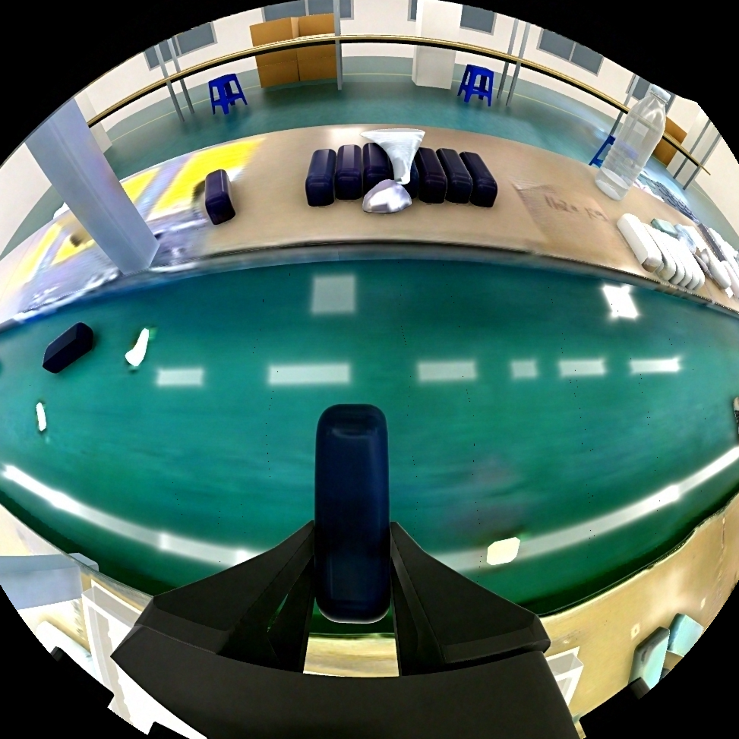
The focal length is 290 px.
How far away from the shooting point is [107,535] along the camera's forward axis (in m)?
0.156

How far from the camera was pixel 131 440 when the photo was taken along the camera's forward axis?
0.191 metres

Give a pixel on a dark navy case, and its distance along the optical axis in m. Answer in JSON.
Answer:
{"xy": [338, 475], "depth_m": 0.095}

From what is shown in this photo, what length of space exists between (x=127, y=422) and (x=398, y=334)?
0.251 m

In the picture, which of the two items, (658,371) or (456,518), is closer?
(456,518)

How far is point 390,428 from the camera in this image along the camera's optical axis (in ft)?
0.648

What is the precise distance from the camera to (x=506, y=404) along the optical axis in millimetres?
203

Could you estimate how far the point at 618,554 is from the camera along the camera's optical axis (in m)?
0.149

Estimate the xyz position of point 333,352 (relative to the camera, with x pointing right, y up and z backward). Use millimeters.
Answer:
(-27, 13, -220)

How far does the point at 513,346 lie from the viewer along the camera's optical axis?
22.1 centimetres

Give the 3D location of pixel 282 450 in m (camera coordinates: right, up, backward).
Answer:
(-0.060, -0.056, -0.192)

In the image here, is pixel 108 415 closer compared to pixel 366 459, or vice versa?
pixel 366 459

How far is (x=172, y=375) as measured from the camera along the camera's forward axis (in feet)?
0.700

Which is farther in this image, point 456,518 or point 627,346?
point 627,346

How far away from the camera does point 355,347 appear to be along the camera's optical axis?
0.221m

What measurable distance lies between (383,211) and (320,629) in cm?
34.4

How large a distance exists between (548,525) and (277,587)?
0.663 ft

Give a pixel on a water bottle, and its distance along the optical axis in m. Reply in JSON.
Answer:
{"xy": [614, 184], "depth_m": 0.279}

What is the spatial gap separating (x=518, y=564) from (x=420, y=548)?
15.2cm
